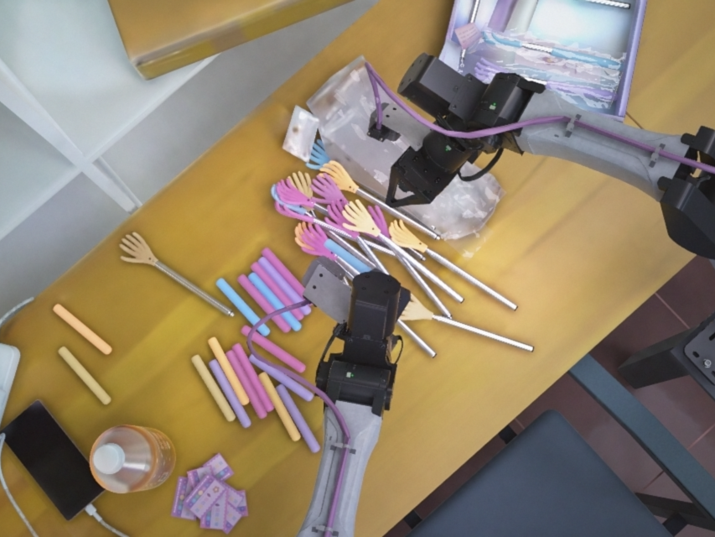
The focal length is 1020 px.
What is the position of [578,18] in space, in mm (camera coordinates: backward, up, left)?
(-1534, 372, -330)

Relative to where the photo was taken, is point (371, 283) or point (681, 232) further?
point (371, 283)

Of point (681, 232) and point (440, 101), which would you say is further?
point (440, 101)

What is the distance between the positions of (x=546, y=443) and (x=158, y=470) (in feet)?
2.27

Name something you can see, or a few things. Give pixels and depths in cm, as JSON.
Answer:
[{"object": "beige rod", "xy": [93, 386], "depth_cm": 146.8}, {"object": "clear bag", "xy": [478, 232], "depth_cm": 147.5}, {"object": "packed back scratcher", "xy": [562, 52], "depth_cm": 149.7}, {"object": "blue cylinder", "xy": [329, 245], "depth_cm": 139.1}, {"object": "black smartphone", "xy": [44, 460], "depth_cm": 145.6}, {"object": "yellow back scratcher", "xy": [361, 222], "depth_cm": 146.6}]

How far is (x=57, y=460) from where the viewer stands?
57.29 inches

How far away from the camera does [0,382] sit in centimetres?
146.3

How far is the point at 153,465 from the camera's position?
1.32 meters

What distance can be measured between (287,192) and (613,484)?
2.415 ft

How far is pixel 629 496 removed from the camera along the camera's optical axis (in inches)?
67.01

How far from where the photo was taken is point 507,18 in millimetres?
1531

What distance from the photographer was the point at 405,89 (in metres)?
1.19

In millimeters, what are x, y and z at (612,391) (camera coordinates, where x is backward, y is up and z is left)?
(-1541, -184, -382)

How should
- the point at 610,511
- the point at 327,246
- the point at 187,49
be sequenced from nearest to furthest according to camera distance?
the point at 187,49, the point at 327,246, the point at 610,511

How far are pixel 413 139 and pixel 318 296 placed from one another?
0.756 ft

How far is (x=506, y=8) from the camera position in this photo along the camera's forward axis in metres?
1.54

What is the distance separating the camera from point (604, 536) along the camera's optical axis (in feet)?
5.55

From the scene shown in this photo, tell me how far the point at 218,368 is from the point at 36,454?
28.9cm
